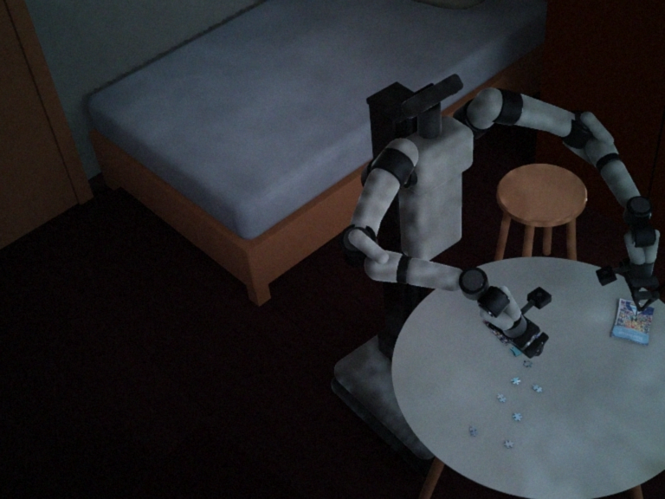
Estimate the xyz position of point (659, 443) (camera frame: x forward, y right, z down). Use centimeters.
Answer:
(230.6, 78.6, 46.7)

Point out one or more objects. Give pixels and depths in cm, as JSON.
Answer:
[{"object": "wooden stool", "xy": [522, 202], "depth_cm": 332.3}, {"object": "colourful puzzle packet", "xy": [635, 320], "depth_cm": 257.3}]

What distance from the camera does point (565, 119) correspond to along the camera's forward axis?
2.49 m

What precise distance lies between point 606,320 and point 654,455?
1.406 feet

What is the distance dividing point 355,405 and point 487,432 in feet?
2.93

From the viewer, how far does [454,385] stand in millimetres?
2481

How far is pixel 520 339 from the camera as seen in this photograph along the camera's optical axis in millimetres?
2181

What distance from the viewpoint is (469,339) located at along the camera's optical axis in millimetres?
2586

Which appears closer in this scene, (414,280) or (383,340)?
(414,280)

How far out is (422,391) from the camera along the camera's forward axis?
2478mm

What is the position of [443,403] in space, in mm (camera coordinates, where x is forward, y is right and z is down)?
(2445, 284, 392)

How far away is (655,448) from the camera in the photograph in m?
2.30

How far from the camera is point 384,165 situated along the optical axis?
2.28 metres

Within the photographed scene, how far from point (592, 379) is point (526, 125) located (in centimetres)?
67.6

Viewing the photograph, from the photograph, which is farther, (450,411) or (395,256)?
(450,411)

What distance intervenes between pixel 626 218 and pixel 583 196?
0.93 meters

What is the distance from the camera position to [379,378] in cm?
315.6

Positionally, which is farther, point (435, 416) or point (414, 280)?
point (435, 416)
